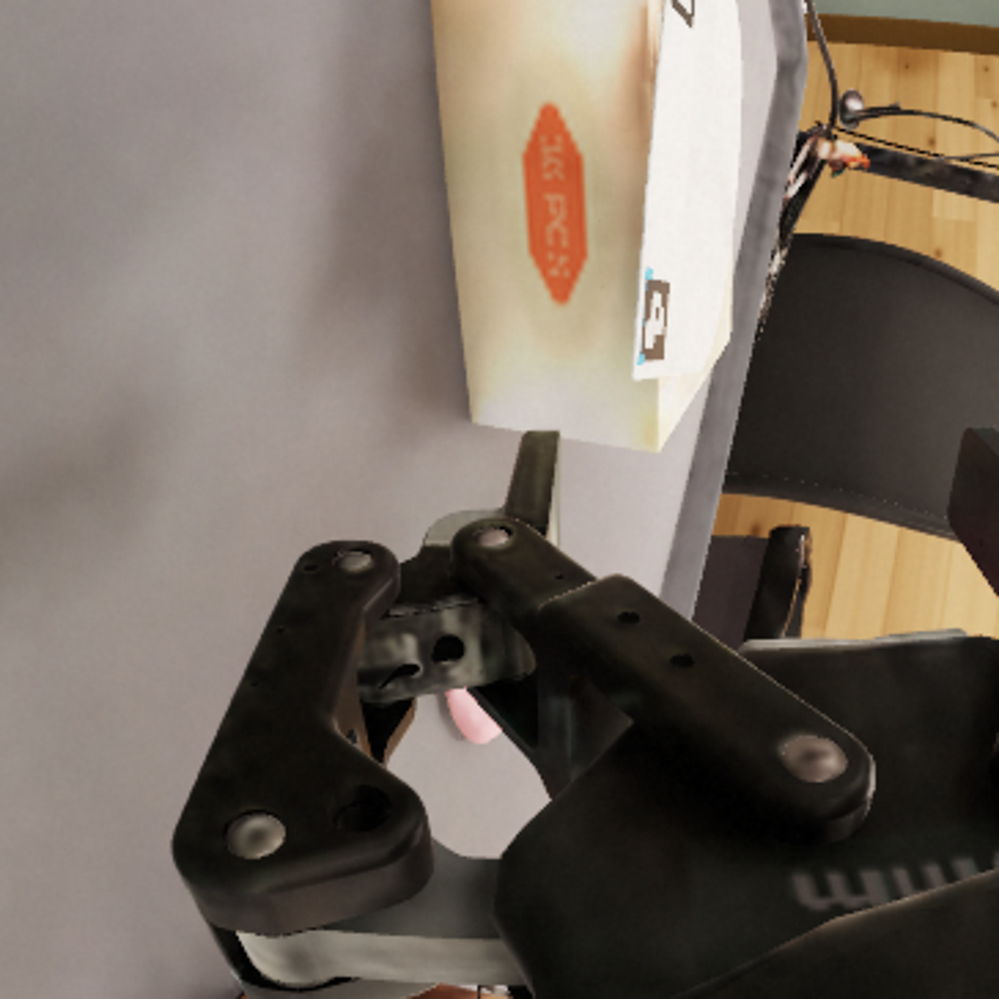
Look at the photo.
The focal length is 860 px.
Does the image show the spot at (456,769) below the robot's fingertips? Yes.
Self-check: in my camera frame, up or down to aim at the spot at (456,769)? Down.
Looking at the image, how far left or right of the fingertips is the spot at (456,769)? 8.0cm left.
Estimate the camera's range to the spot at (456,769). 27.6cm.
